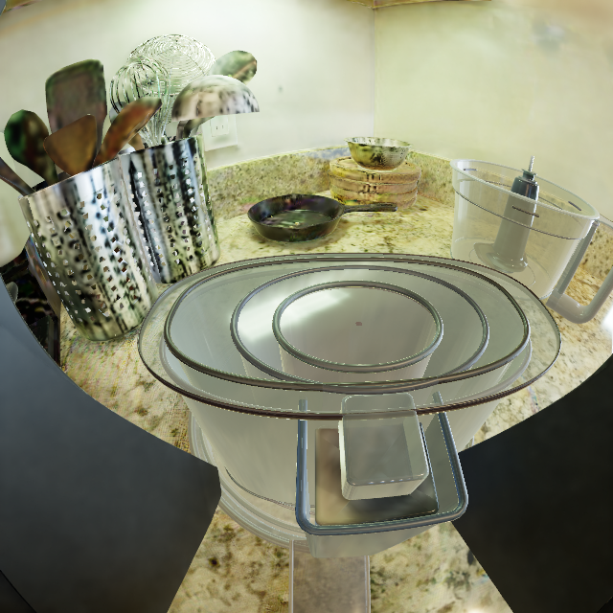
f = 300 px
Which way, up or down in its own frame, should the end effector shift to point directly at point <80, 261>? up
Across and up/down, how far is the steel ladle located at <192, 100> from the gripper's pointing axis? 10.5 cm left / 22.0 cm up
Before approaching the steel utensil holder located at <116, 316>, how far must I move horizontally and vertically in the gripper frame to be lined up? 20.9 cm left / 2.9 cm up
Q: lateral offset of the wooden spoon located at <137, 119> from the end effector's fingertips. 17.1 cm left
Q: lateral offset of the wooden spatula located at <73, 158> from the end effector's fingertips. 24.3 cm left
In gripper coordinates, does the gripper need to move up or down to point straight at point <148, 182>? up
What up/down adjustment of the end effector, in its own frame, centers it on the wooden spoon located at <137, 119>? 22.5 cm up
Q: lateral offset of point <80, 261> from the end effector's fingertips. 22.0 cm left
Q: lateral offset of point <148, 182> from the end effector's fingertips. 18.1 cm left
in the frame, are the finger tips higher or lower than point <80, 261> lower
